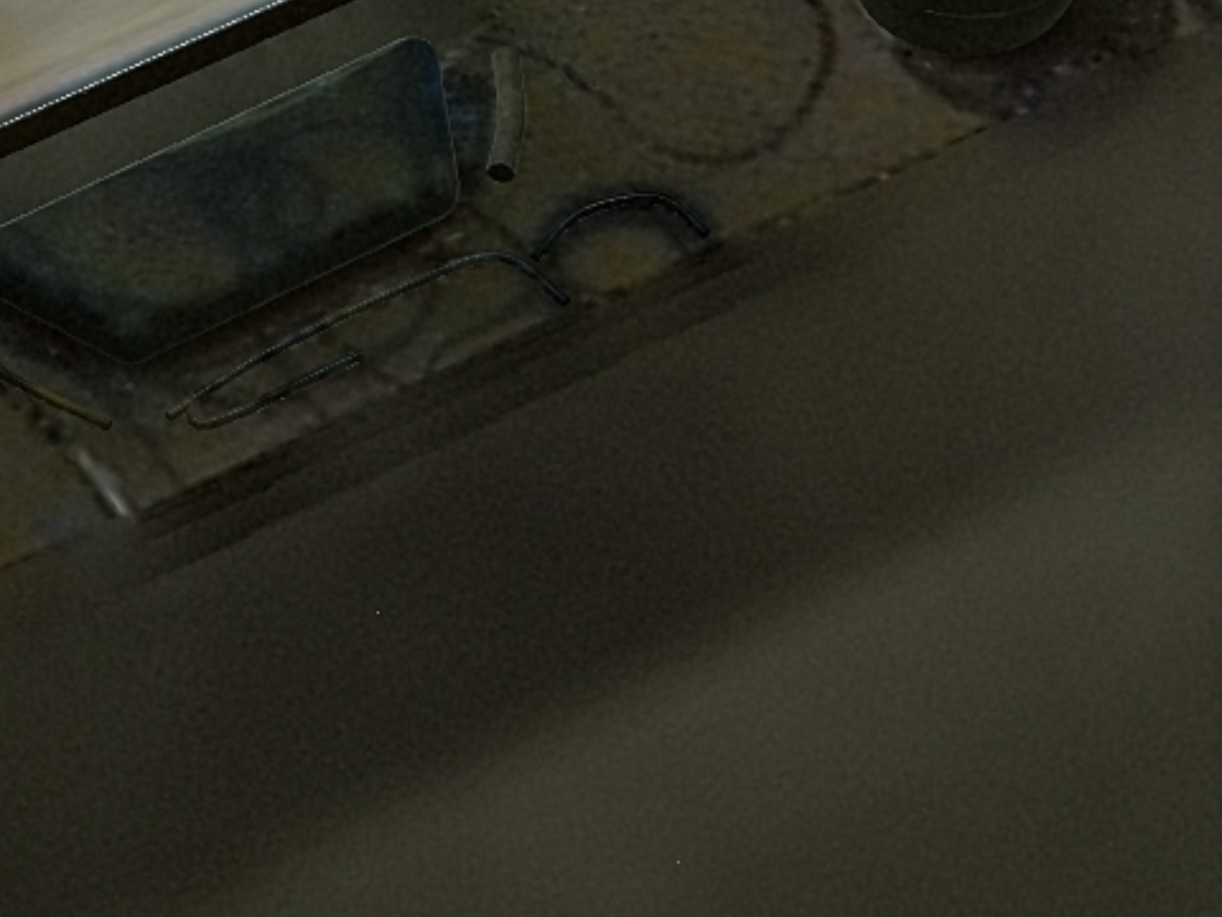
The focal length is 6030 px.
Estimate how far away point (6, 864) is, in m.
4.12
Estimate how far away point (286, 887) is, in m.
4.11
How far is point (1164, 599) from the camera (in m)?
4.27
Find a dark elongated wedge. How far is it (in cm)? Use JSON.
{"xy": [179, 278], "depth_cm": 438.6}
